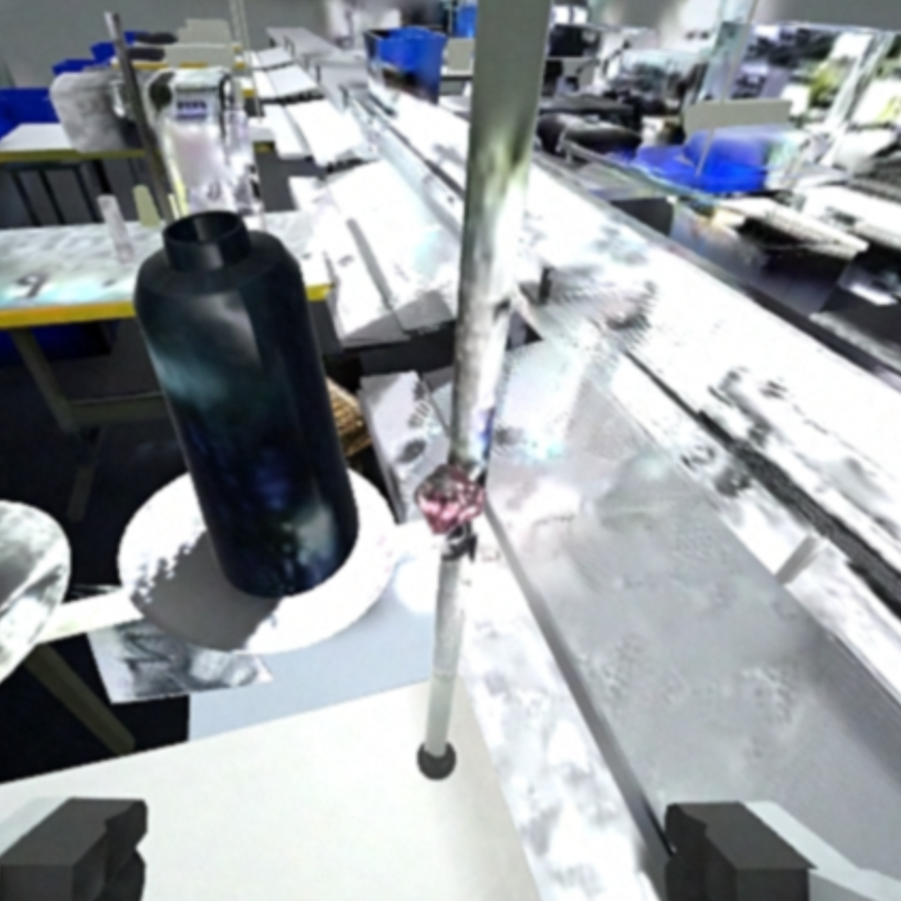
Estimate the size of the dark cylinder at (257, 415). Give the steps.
Physical size: about 14.1 cm
Opposite edges: (193, 213), (313, 587)
Size in pixels = sqrt((313 - 193)^2 + (587 - 213)^2) = 393 px
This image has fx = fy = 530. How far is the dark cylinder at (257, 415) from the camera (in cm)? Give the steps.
Distance = focal length * physical size / size in pixels = 530 * 14.1 / 393 = 19.0 cm
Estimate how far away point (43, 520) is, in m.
0.254
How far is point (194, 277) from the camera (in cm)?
14.5
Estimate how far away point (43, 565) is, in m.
0.235
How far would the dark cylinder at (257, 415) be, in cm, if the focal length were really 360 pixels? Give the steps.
Distance = focal length * physical size / size in pixels = 360 * 14.1 / 393 = 12.9 cm
